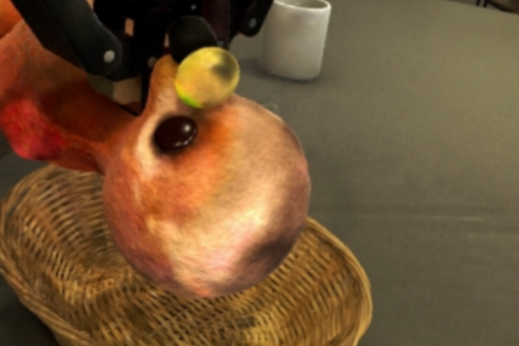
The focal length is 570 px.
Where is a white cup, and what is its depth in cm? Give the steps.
Location: (285, 20)
Edge pixels: (263, 31), (324, 41)
Apparent span = sqrt((324 - 263)^2 + (41 - 31)^2) = 62 px
Physical span ≈ 7.9 cm
Depth = focal length * physical span / apparent span = 570 * 7.9 / 62 = 72.6 cm
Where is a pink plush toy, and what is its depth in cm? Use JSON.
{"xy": [229, 166], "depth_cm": 18.7}
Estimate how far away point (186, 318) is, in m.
0.341
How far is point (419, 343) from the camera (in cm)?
35.4
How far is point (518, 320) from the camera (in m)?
0.388
